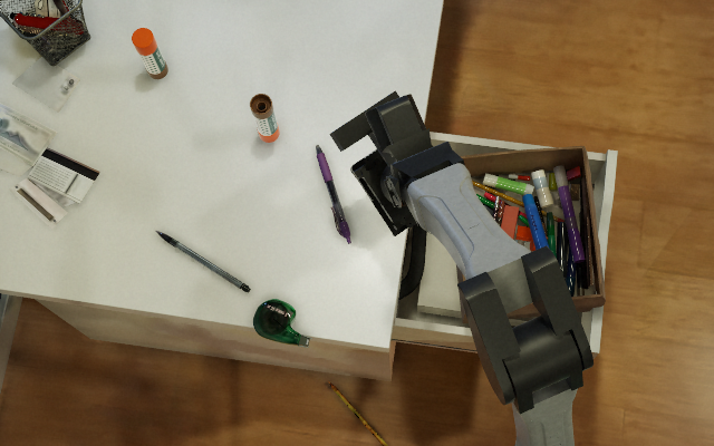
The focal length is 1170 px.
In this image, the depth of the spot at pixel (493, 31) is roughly 2.41m.
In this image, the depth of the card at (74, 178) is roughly 1.56m.
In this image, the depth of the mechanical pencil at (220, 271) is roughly 1.51m.
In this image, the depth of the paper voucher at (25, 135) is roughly 1.58m.
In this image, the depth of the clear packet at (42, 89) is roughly 1.60m.
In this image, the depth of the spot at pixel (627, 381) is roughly 2.20m.
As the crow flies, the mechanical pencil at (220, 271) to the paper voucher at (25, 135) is 0.33m.
